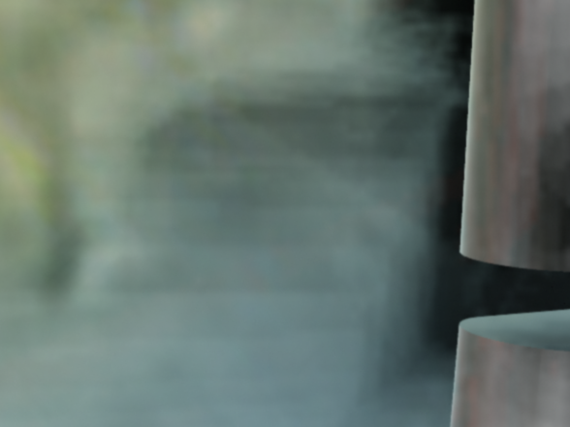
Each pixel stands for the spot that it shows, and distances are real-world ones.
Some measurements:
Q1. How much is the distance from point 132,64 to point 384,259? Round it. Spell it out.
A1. Four centimetres

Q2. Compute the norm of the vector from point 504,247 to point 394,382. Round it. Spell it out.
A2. Five centimetres

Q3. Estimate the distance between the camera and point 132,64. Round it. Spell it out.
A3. Thirteen centimetres

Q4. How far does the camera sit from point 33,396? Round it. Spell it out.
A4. Thirteen centimetres

